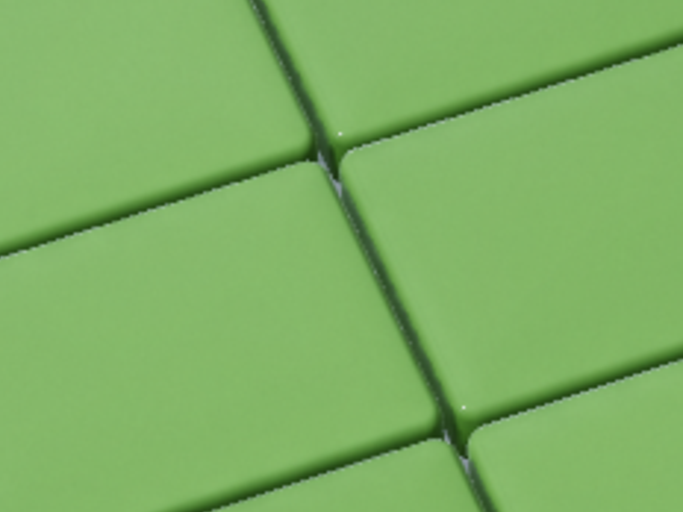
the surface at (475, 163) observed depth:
58 cm
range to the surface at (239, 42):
60 cm
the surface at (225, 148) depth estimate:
59 cm
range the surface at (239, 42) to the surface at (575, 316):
5 cm
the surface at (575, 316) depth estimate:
57 cm
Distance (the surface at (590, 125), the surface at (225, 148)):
4 cm
